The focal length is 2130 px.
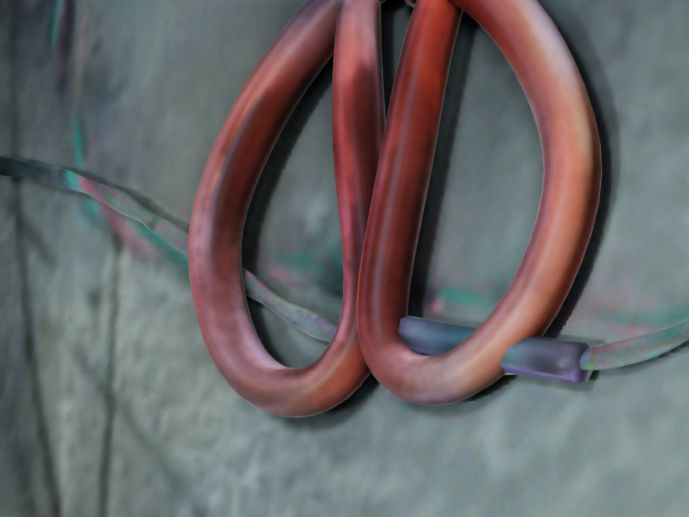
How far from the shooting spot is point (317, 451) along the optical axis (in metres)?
0.47

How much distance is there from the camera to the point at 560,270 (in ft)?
1.40

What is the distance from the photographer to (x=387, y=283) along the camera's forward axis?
454mm

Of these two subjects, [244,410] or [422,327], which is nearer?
[422,327]

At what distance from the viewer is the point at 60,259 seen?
0.56 meters

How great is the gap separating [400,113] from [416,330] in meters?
0.05

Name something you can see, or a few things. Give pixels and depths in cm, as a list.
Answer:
- red handled scissors (369, 229): 45.8 cm

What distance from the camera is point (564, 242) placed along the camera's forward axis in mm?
425

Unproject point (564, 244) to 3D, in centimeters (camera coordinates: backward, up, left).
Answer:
(-42.5, 0.3, -4.4)

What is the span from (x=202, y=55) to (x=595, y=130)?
139 millimetres

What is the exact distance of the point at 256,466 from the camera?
1.601ft

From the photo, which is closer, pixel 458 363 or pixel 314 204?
pixel 458 363

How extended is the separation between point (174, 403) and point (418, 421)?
0.08 m

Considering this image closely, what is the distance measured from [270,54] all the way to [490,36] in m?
0.07

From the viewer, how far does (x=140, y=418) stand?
1.710ft

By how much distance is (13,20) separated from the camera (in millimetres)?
602

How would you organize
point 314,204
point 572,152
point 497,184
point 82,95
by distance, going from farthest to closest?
point 82,95, point 314,204, point 497,184, point 572,152

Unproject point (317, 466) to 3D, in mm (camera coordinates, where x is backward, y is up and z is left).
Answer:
(-474, -46, 6)
